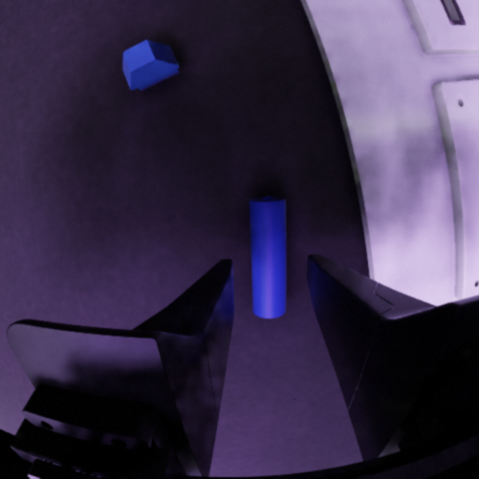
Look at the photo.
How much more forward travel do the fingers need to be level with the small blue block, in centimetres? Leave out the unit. 0.9
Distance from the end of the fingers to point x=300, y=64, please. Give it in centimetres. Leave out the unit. 8.6
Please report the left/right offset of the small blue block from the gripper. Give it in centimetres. left by 4.5
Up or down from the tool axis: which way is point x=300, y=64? up
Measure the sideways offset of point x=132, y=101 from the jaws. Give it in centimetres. left by 5.8
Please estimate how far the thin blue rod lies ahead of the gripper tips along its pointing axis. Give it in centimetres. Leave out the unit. 0.6
